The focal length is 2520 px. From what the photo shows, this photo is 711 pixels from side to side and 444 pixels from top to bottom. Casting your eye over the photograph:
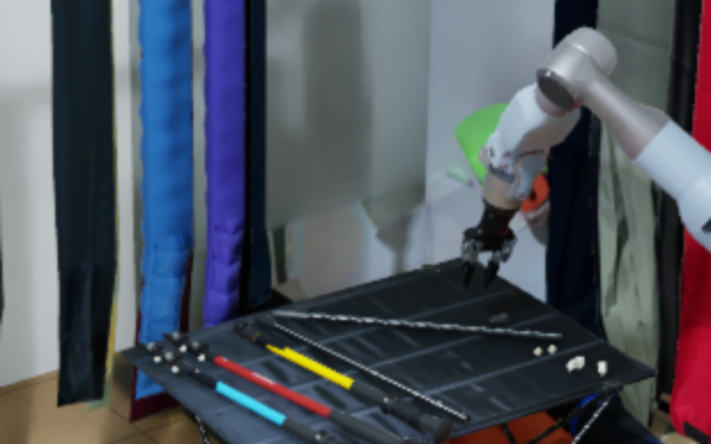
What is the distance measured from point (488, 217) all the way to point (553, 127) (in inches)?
12.29

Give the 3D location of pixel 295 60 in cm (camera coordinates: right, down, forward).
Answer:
(-12.8, -34.3, 537.1)

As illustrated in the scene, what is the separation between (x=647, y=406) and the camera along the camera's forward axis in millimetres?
5021

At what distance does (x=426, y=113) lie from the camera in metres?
5.616

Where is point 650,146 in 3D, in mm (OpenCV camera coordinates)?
(448, -115, 3831)

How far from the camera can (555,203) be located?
16.239ft

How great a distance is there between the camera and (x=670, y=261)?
4.823 m

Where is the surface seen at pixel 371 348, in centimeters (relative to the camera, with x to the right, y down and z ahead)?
(2.8, 21.8, 433.7)

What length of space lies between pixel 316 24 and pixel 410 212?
22.01 inches

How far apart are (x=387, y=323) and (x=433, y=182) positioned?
1293 millimetres

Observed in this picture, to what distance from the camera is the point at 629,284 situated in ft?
16.232

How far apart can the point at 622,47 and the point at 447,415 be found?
973 millimetres

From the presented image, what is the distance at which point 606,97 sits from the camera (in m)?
3.834

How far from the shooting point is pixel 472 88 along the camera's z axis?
5.464 m

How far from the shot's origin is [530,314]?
4469mm

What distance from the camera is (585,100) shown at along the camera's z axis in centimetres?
385.3
